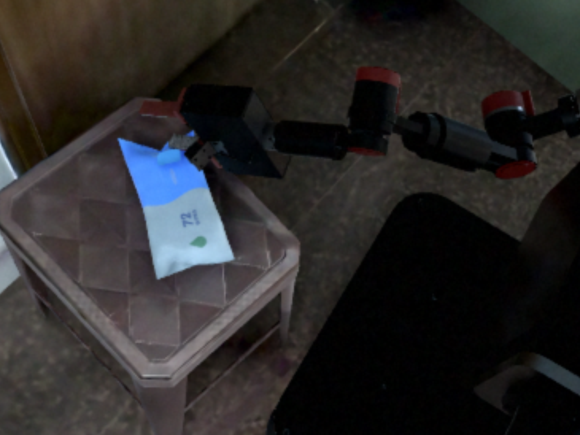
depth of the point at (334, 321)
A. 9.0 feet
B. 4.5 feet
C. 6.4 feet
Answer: B
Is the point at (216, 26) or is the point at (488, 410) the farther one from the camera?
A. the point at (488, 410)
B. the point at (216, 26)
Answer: B
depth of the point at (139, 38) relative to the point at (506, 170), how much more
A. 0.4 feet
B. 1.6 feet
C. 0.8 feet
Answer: B
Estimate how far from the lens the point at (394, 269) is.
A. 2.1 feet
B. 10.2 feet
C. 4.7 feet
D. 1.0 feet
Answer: C
